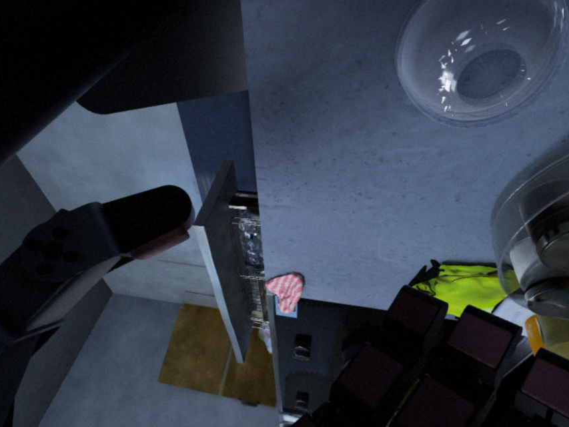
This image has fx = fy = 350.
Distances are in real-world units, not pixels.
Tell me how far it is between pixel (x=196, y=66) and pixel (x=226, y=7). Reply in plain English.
roughly 15.4 centimeters
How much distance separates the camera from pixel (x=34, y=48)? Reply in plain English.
Close to 37.2 centimeters.
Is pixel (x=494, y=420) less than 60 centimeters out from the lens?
no
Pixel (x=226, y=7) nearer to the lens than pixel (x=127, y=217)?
no
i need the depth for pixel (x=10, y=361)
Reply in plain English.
Close to 11.2 centimeters.
